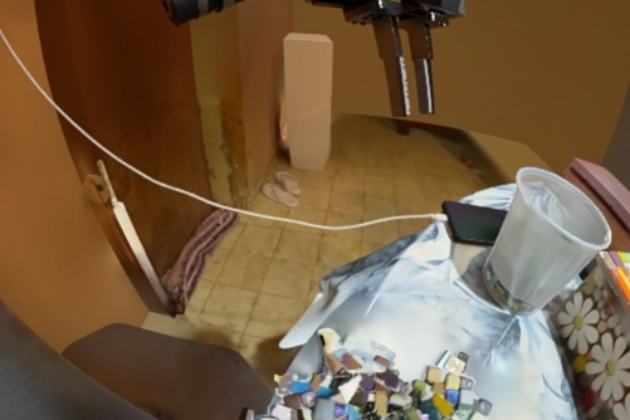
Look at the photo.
[request] how much the gripper must go left-right, up-down and front-back for touching the translucent plastic tub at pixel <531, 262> (mm)? Leave out the unit. Use signs: + is left and down and forward.
[reply] [-222, -89, 24]
[request] Is the gripper more to the left than the spot at pixel <34, 341> is?
[reply] Nope.
[request] left/right + up/down from the gripper's centerline to the spot at pixel <337, 385>
Use mm. Leave out the unit. Count left and down as positive.
[reply] [-46, -6]
